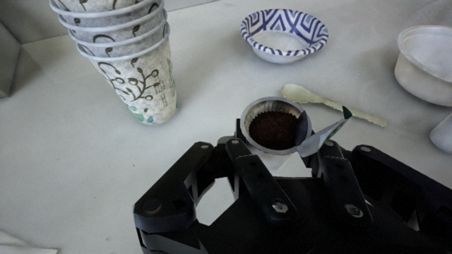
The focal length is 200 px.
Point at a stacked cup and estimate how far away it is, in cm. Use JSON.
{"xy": [133, 46], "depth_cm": 17.4}
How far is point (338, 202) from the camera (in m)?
0.07
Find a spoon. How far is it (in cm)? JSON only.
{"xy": [301, 97], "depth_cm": 29.8}
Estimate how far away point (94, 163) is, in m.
0.24
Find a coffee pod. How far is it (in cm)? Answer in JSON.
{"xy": [285, 124], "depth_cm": 15.1}
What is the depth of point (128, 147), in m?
0.25
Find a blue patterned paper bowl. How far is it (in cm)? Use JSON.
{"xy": [278, 38], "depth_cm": 39.8}
